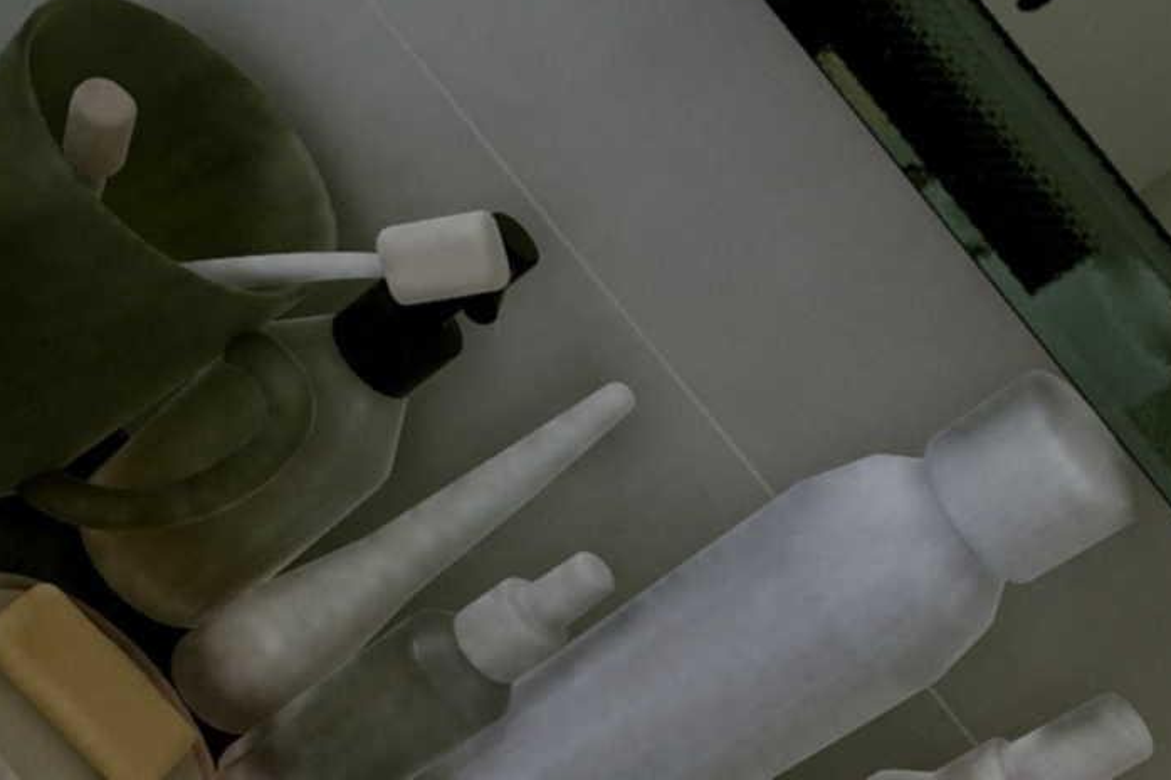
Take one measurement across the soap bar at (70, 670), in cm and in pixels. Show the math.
Actual size ≈ 5.2 cm
Edge pixels: (8, 606), (167, 771)
Apparent size = sqrt((167 - 8)^2 + (771 - 606)^2) = 229 px
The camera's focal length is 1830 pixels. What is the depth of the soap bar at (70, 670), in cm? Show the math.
Depth = focal length * actual size / apparent size = 1830 * 5.2 / 229 = 41.6 cm
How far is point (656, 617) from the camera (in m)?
0.423
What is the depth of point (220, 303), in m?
0.406
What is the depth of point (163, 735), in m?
0.427
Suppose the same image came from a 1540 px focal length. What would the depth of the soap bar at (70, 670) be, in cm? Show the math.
Depth = focal length * actual size / apparent size = 1540 * 5.2 / 229 = 35.0 cm
